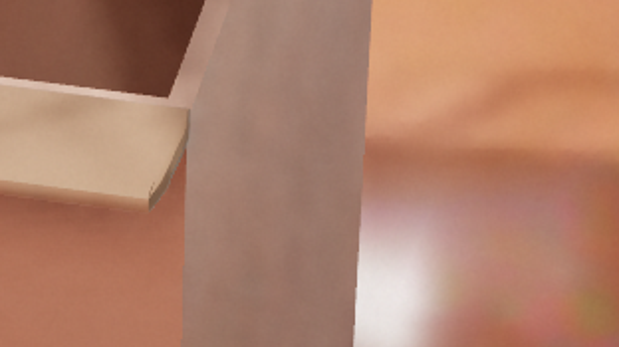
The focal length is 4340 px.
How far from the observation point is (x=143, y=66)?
0.574m

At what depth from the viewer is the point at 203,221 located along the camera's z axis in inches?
17.43

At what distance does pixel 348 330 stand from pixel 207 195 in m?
0.147

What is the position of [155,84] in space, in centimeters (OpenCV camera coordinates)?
(-2.0, -1.2, 57.6)

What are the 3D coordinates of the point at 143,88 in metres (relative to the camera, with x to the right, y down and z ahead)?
(-0.022, -0.011, 0.576)

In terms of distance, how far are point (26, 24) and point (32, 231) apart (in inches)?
5.61

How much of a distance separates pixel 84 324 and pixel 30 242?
0.011 m

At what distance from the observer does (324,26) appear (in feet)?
1.706

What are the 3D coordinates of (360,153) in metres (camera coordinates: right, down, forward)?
(0.007, -0.003, 0.575)

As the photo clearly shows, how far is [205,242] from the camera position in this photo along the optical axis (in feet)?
1.463

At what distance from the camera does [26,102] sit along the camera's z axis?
423mm

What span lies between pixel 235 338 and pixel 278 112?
2.8 centimetres

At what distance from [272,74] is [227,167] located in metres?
0.028

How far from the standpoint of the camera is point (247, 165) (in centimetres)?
46.9

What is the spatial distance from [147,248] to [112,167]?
0.018 m

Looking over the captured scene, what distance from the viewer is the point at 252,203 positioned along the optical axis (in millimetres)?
478

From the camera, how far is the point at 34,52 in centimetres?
57.6

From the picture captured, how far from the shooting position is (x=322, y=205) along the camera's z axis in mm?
541
